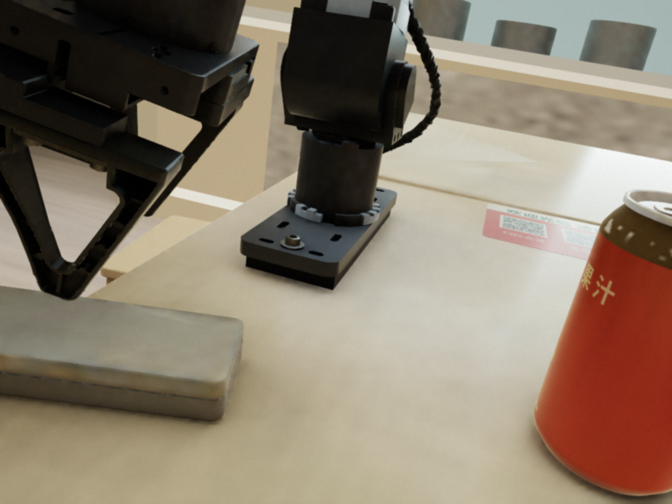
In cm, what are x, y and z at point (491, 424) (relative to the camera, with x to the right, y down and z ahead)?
(7.2, 8.0, 25.6)

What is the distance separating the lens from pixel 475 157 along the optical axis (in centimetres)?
83.4

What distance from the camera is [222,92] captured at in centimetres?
20.6

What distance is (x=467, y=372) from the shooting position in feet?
0.96

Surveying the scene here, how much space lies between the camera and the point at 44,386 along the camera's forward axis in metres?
0.22

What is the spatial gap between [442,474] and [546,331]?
16.2 cm

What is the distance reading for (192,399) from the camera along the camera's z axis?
0.737 feet

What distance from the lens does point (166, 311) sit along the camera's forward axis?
0.27 m

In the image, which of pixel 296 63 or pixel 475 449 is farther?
pixel 296 63

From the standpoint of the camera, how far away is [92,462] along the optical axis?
0.665 feet

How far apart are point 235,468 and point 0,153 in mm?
136

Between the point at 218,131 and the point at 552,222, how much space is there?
16.88 inches

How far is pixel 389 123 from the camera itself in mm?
377

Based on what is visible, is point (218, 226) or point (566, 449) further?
point (218, 226)

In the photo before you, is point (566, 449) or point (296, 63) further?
point (296, 63)

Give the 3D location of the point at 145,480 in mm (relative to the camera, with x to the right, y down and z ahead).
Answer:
(-69, 82, 198)

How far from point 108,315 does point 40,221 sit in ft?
0.24
